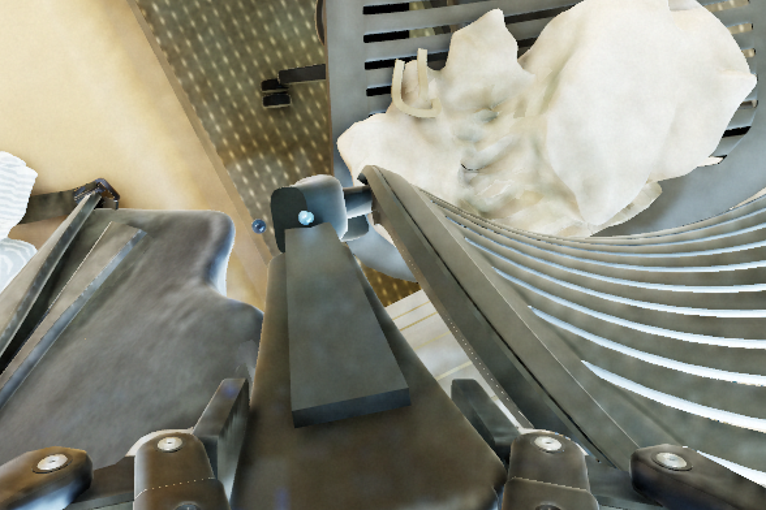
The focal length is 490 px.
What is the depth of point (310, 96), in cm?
88.3
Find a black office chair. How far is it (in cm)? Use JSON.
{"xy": [413, 463], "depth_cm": 9.2}
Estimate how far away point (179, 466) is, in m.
0.081
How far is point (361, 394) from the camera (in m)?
0.116
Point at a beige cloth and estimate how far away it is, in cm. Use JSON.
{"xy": [537, 147], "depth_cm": 43.8}
